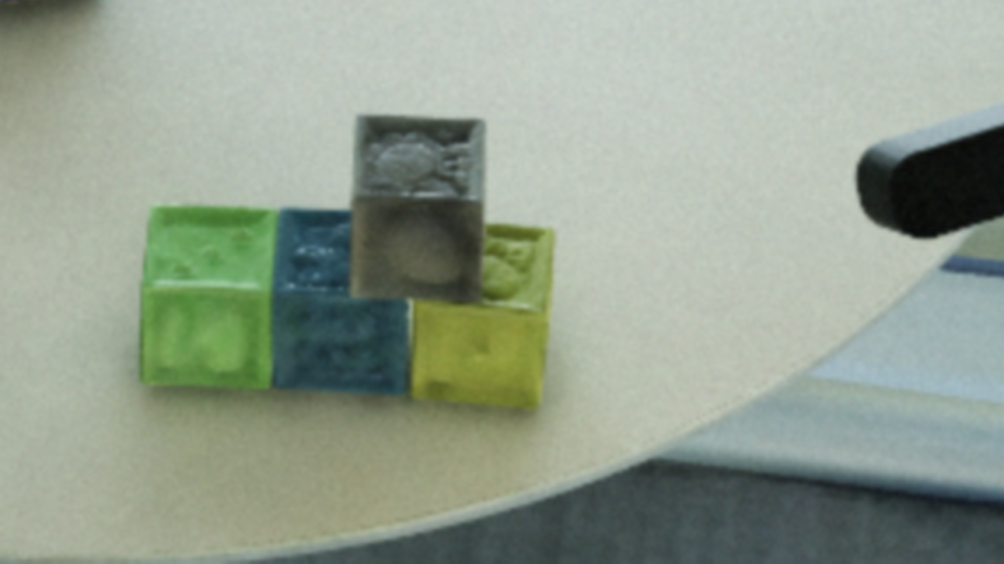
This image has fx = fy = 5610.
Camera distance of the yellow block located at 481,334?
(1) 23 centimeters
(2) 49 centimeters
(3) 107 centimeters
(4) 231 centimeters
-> 4
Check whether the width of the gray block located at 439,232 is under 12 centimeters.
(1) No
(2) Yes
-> 2
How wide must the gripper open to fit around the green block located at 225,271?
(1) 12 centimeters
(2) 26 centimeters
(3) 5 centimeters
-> 3
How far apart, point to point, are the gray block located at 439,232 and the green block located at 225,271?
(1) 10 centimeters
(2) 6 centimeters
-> 1
